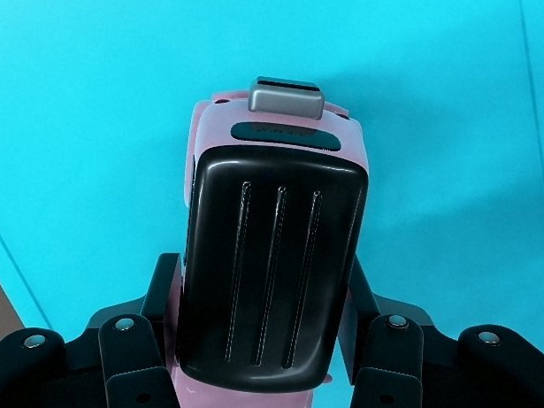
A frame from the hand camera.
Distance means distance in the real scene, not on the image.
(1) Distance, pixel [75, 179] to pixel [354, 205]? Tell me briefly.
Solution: I get 4.7 inches.
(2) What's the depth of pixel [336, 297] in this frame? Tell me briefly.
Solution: Depth: 5.2 inches.
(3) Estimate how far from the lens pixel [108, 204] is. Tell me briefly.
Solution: The camera is 8.1 inches from pixel [108, 204].
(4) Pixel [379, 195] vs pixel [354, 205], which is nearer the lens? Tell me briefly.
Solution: The nearer one is pixel [354, 205].
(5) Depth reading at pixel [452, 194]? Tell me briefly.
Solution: About 8.2 inches from the camera.
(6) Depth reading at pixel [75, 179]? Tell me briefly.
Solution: Maybe 7.9 inches.
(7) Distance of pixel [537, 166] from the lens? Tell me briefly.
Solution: Roughly 8.0 inches from the viewpoint.
